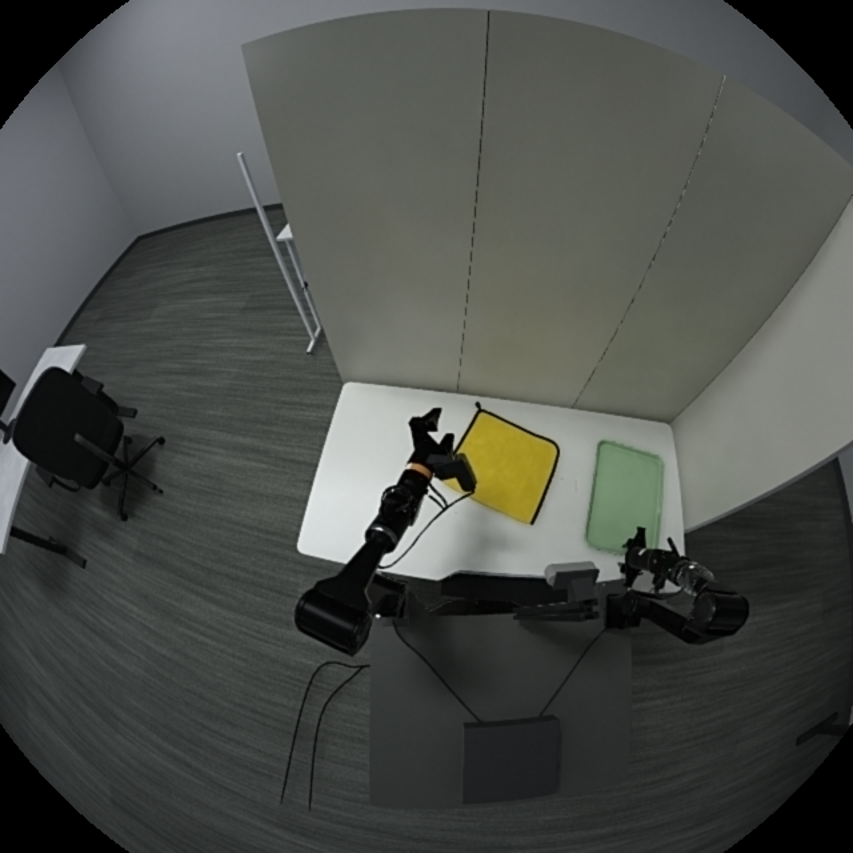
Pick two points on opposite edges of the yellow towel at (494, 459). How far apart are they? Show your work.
Actual size ≈ 30.5 cm
Endpoints: (458, 443), (550, 485)
Size in pixels = √((550 - 458)² + (485 - 443)²) = 101 px
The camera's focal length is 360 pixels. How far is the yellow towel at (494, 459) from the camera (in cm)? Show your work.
Depth = focal length · actual size / size in pixels = 360 · 30.5 / 101 = 108.7 cm
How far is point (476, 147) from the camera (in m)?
0.49
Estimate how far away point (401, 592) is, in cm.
67.0
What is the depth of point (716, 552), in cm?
152.0
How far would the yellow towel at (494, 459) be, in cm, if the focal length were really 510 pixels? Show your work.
Depth = focal length · actual size / size in pixels = 510 · 30.5 / 101 = 154.0 cm
